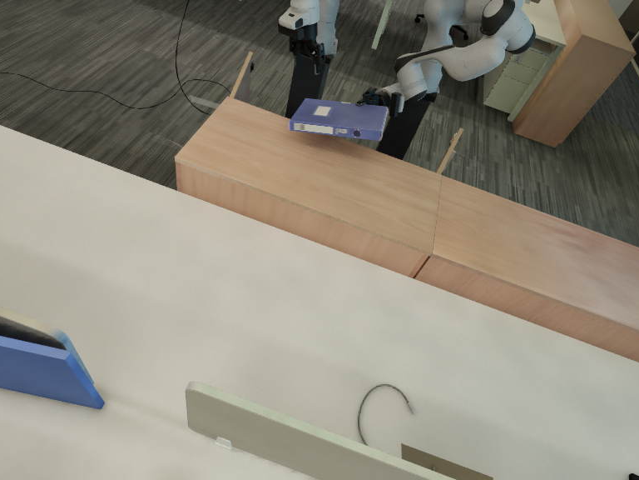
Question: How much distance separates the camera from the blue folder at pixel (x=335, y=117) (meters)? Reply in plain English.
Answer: Its depth is about 1.5 meters.

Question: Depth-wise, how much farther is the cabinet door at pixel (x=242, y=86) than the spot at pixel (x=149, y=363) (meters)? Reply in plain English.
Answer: The gap is 0.7 meters.

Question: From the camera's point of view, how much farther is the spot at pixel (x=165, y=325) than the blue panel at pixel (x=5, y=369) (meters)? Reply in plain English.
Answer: Something like 0.3 meters.

